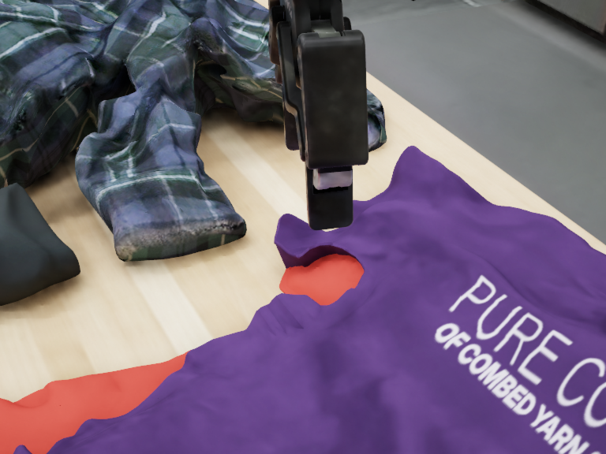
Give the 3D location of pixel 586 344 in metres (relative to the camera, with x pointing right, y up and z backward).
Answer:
(0.160, -0.066, -0.544)

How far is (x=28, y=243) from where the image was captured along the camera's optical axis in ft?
2.094

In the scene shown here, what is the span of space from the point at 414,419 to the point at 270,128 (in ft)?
1.379

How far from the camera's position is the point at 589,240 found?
28.66 inches

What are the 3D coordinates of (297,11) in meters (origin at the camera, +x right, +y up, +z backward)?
(-0.002, 0.096, -0.427)

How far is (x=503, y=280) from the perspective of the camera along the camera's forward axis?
0.588 meters

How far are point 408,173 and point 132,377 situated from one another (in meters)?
0.259

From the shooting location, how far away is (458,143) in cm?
85.8

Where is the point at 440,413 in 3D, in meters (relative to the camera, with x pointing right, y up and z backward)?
(0.075, -0.102, -0.525)

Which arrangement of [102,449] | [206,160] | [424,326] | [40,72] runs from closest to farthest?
1. [102,449]
2. [424,326]
3. [40,72]
4. [206,160]

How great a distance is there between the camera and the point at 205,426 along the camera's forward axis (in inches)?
20.39

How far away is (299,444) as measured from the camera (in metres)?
0.515

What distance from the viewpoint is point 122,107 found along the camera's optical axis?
29.66 inches

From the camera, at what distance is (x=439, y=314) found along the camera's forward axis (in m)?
0.571

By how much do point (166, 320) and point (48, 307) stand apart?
83 mm

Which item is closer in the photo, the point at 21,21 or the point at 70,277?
the point at 70,277

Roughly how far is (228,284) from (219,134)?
23.1 cm

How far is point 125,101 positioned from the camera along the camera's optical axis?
0.752 meters

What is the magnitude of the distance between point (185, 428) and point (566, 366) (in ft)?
0.691

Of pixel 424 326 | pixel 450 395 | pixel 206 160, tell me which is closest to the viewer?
pixel 450 395

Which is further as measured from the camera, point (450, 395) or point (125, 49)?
point (125, 49)

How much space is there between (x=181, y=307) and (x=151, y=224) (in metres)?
0.065
